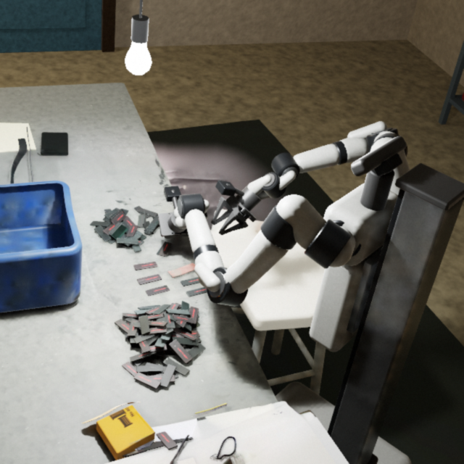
I'd like to know the width of the yellow cardboard box. In feet, please. Leave out the unit.
0.3
Guess how far the long black flat strap @ <19, 156> is from the lens. In feet, please. Leave out the unit.
8.3
distance camera the yellow cardboard box
In feet, please. Leave out the unit.
5.5
Need depth of the white paper sheets @ <274, 441> from the camera. In feet, please. Leave out the unit.
5.5
